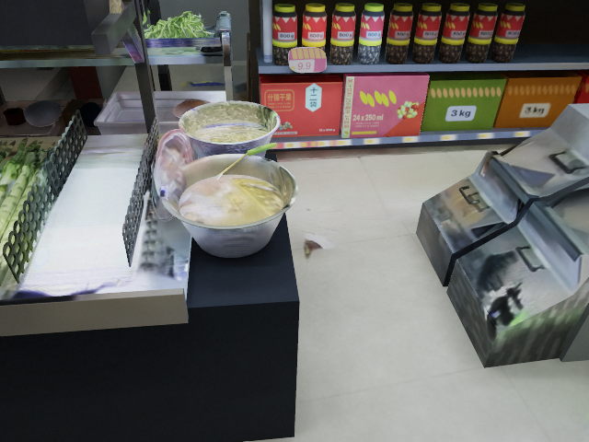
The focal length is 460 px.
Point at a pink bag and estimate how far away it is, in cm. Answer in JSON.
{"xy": [178, 149], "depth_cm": 133.8}
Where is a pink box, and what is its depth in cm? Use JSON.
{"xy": [402, 95], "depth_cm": 283.3}
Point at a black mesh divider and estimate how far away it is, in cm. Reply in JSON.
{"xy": [54, 181], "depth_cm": 135.1}
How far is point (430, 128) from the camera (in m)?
3.04
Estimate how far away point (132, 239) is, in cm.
114.1
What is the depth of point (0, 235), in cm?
118.3
